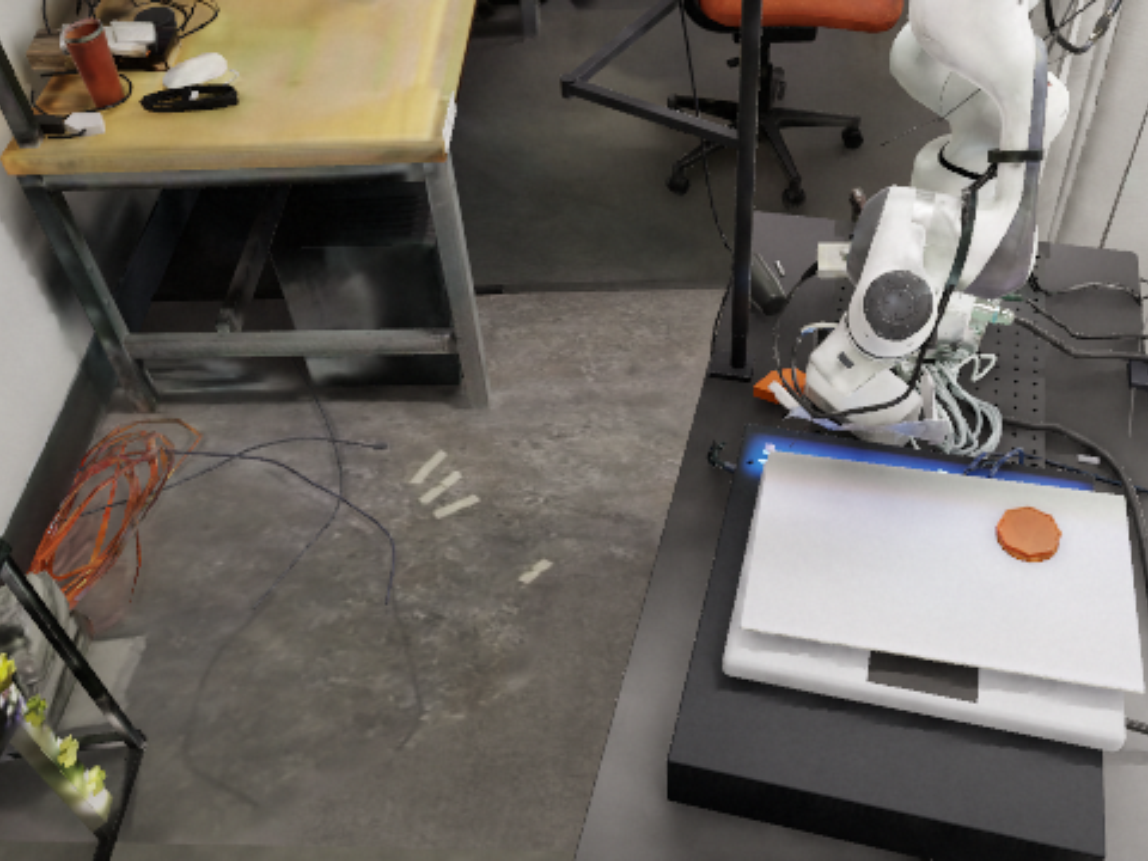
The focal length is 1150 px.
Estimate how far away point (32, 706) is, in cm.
170.2
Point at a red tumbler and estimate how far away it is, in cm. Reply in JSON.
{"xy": [89, 44], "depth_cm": 227.8}
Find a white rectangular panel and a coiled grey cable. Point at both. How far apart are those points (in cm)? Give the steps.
White rectangular panel: pixel (881, 570), depth ≈ 125.6 cm
Coiled grey cable: pixel (948, 443), depth ≈ 150.4 cm
Difference across the image ≈ 20.5 cm
Depth difference = 150.4 − 125.6 = 24.8 cm
Total distance = √(difference across the image² + depth difference²) = √(20.5² + 24.8²) = 32.2 cm
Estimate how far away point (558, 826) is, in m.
2.073
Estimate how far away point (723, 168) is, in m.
3.375
